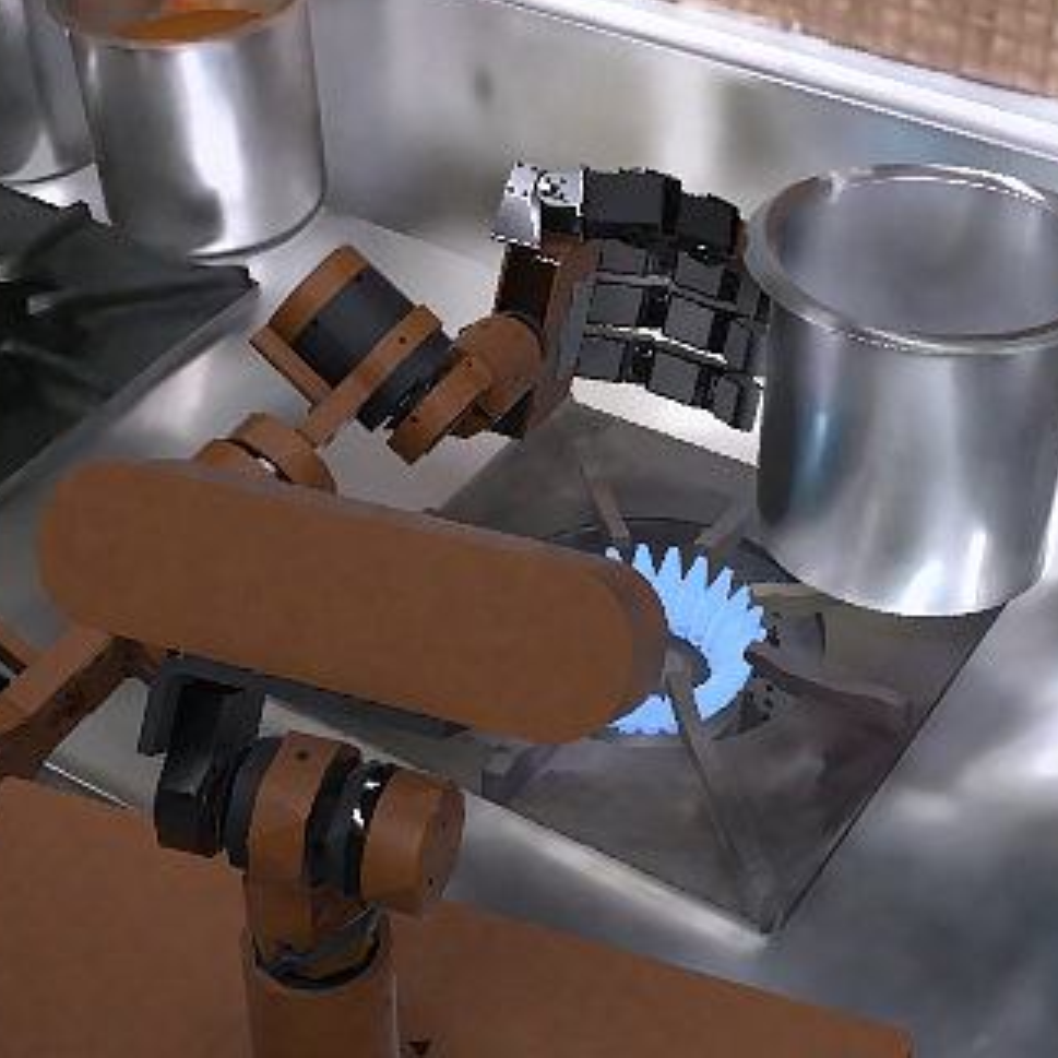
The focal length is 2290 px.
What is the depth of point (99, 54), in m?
1.724
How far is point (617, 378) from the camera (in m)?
1.511
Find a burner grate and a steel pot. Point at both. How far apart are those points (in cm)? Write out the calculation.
Burner grate: pixel (119, 296), depth ≈ 179.6 cm
Steel pot: pixel (935, 453), depth ≈ 133.1 cm
Gap in the image plane ≈ 55.3 cm
Depth gap = 179.6 - 133.1 = 46.5 cm
Straight-line distance = sqrt(gap in the image plane^2 + depth gap^2) = sqrt(55.3^2 + 46.5^2) = 72.3 cm
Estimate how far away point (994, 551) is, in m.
1.372
